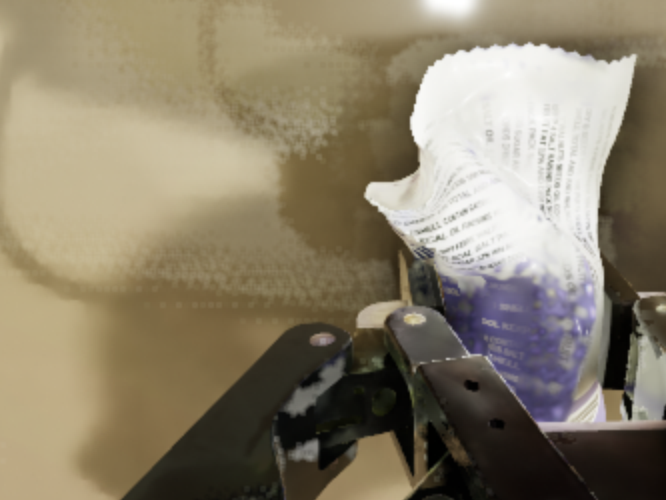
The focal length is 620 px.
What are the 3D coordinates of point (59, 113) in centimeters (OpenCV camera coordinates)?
(-6.8, -3.4, 15.9)

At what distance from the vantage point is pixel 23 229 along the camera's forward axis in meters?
0.171

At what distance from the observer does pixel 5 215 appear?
6.66 inches

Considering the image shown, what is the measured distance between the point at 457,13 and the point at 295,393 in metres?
0.098

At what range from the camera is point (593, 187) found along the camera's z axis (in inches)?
5.69

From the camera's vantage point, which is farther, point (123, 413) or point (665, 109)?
point (123, 413)

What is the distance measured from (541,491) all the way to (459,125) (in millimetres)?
83

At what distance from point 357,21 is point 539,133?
51 millimetres

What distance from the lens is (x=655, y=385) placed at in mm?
103

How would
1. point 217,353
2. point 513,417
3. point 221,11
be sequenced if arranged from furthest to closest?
point 217,353 → point 221,11 → point 513,417

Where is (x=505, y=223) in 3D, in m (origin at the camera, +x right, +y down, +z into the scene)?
(0.034, -0.005, 0.124)

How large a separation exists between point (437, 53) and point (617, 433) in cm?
9.7

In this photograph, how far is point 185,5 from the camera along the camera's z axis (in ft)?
0.487

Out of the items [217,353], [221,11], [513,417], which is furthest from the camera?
[217,353]

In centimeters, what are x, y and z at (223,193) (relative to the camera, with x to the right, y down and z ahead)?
(-2.9, -1.5, 16.5)

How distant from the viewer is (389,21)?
0.486ft

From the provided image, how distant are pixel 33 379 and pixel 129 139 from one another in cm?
8.1

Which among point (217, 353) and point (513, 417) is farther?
point (217, 353)

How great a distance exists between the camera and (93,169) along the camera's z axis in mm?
164

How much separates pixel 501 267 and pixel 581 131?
0.123ft

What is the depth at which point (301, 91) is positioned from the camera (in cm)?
15.5

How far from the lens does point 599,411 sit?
0.149 m
